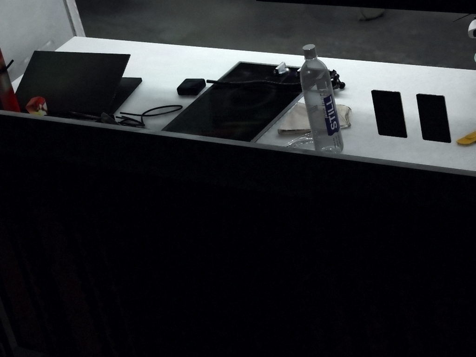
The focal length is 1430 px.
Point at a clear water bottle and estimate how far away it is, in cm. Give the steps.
Position in the image: (317, 115)
Edges: (306, 110), (335, 104)
Apparent size = sqrt((335 - 306)^2 + (110 - 104)^2) = 30 px
Real size: about 7.2 cm
Depth = focal length * real size / apparent size = 1430 * 7.2 / 30 = 343.2 cm
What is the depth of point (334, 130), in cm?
350.0
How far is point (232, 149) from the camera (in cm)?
349.9
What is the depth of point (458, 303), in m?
3.373
